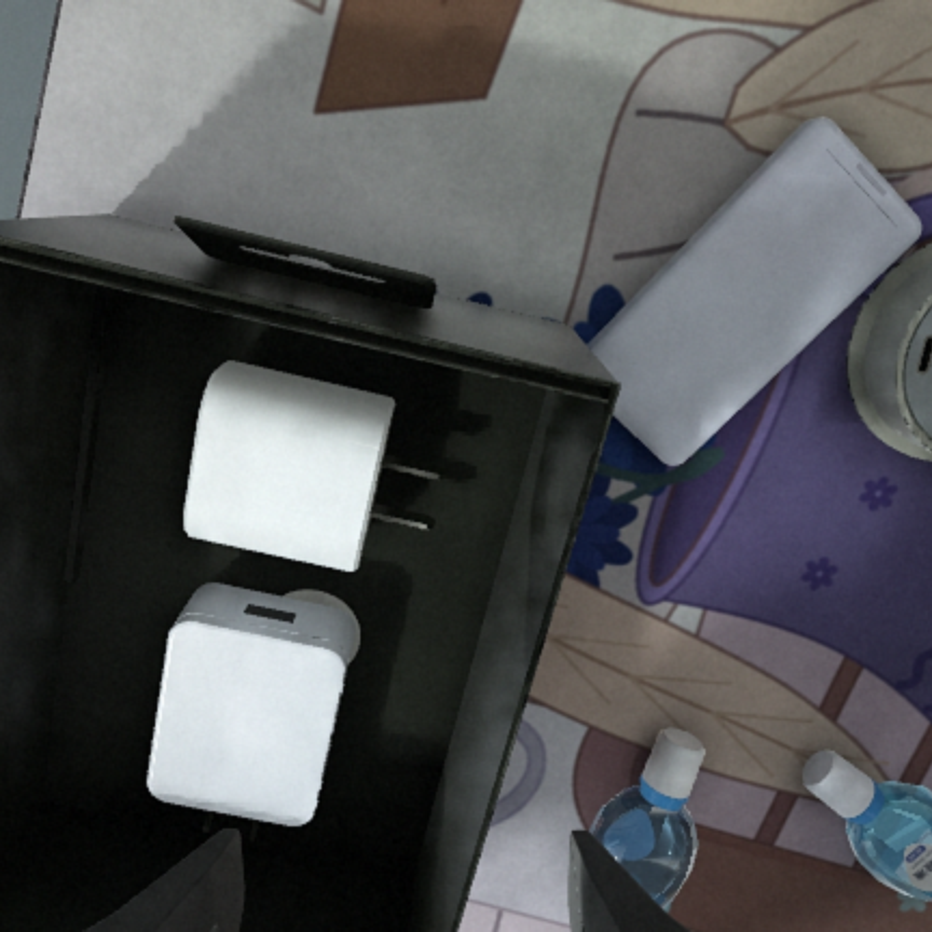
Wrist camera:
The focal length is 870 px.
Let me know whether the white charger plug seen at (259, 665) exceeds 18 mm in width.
yes

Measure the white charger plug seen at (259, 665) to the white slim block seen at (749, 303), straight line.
Around 149 mm.

